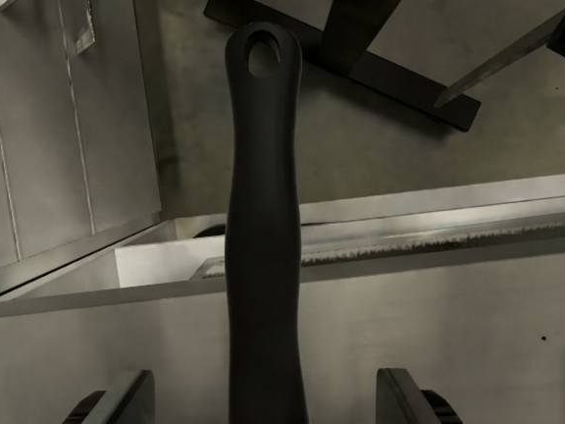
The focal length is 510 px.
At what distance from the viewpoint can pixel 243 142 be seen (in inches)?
6.18

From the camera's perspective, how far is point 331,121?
1.160 meters

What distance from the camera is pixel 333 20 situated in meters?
0.770

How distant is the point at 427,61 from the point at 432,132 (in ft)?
0.515

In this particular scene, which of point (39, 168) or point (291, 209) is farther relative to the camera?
point (39, 168)

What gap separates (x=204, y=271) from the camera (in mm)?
573

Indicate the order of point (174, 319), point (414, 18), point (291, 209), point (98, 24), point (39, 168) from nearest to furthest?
point (291, 209) → point (174, 319) → point (39, 168) → point (98, 24) → point (414, 18)

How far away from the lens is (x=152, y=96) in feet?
3.787

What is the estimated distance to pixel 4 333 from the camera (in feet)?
0.832

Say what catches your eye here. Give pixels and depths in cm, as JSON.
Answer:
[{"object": "frying pan", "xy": [270, 188], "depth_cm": 15.7}]

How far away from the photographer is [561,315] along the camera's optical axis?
25.4cm

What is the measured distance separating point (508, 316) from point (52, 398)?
0.756 ft

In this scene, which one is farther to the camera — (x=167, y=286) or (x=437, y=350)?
(x=167, y=286)

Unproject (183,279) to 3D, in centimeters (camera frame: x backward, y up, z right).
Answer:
(-67.4, -8.8, -13.0)

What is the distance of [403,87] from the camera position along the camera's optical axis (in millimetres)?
1079

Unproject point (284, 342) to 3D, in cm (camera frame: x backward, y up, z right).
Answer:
(-17.5, -4.4, 0.1)

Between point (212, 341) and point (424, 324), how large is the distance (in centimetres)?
10.5

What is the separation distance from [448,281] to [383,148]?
3.091 feet
